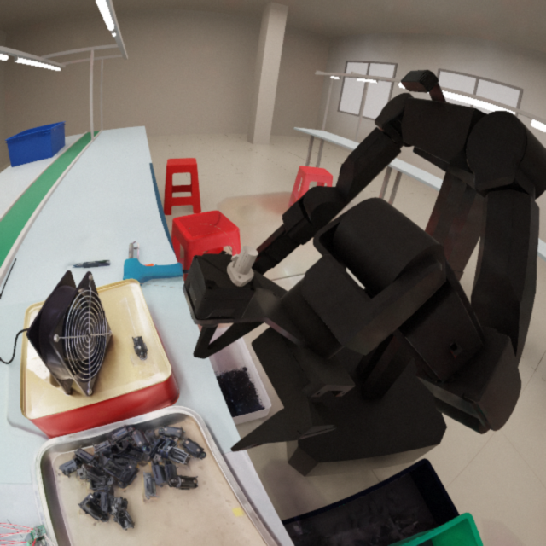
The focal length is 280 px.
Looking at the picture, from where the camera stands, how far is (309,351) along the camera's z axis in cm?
16.8

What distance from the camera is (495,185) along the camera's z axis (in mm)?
297

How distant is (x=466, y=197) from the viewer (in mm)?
515

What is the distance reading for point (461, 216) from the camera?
533 millimetres

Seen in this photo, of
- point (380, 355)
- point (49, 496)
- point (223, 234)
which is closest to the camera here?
point (49, 496)

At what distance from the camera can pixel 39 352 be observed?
23.0 cm

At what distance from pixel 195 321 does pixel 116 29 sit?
182.7cm

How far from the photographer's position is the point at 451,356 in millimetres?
234

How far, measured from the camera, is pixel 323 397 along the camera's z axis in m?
0.938

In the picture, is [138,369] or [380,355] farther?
[380,355]

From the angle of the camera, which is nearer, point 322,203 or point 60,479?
point 60,479

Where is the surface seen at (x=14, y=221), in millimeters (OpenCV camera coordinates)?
(-966, -193, 722)

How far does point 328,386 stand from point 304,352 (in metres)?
0.025

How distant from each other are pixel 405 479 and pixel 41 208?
169.9 cm

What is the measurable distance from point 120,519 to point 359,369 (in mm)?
966

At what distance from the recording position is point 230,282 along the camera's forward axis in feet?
0.397

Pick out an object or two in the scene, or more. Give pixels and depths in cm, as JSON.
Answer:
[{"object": "white plastic box", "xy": [229, 352], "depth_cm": 135.8}, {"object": "steel tray", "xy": [103, 431], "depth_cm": 28.8}, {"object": "black fan", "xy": [84, 326], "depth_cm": 29.3}]

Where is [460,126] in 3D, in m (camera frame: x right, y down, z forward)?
(0.328, -0.256, 0.369)
